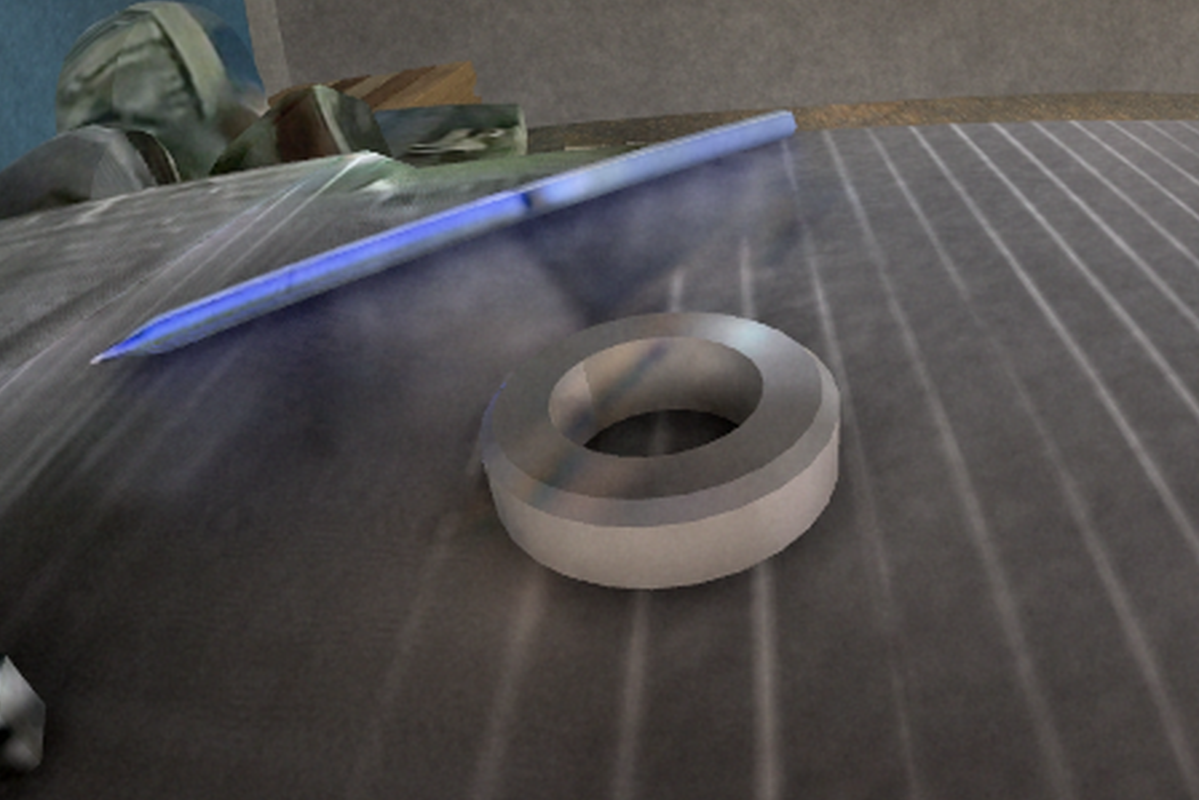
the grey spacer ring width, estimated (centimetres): 4
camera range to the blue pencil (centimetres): 14
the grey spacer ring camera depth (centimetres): 8
